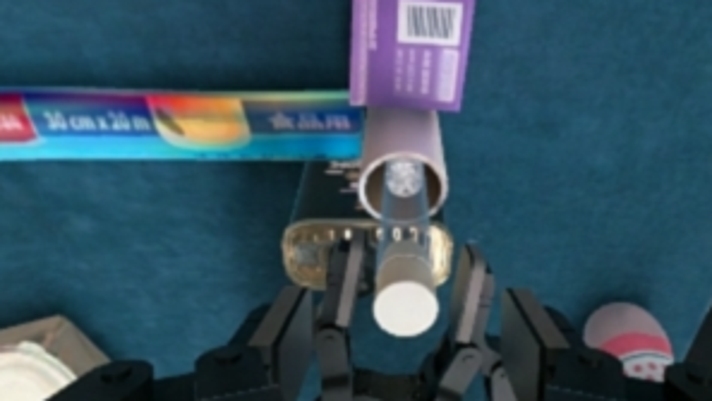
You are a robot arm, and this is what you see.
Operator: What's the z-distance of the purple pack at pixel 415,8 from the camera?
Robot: About 26.2 cm.
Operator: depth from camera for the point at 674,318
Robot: About 46.9 cm.
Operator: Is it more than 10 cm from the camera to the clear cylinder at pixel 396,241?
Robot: Yep.
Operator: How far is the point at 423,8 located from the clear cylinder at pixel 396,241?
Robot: About 13.7 cm.
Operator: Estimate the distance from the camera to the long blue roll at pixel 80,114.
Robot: About 32.7 cm.
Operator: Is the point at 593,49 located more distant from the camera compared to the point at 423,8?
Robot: Yep.
